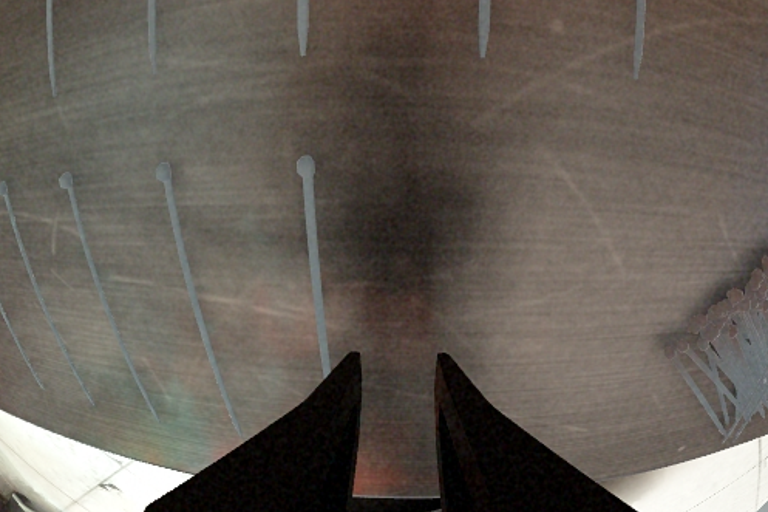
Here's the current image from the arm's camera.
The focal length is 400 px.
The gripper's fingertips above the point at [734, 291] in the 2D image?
No.

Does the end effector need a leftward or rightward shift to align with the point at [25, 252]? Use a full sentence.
To bring the tool in line with the point at [25, 252], nudge it left.

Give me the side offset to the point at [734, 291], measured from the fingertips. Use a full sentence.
In the left-right direction, the point at [734, 291] is displaced from the claw by 121 millimetres right.

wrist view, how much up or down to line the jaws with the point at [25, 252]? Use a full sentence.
To bring the jaws onto the point at [25, 252] vertically in the wrist view, the gripper should travel 31 millimetres up.

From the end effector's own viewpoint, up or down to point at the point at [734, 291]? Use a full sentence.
In the gripper's camera frame, the direction toward the point at [734, 291] is up.

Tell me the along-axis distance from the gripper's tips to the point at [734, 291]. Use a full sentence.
Along the tool axis, the point at [734, 291] sits beyond the tool tip by 7 millimetres.

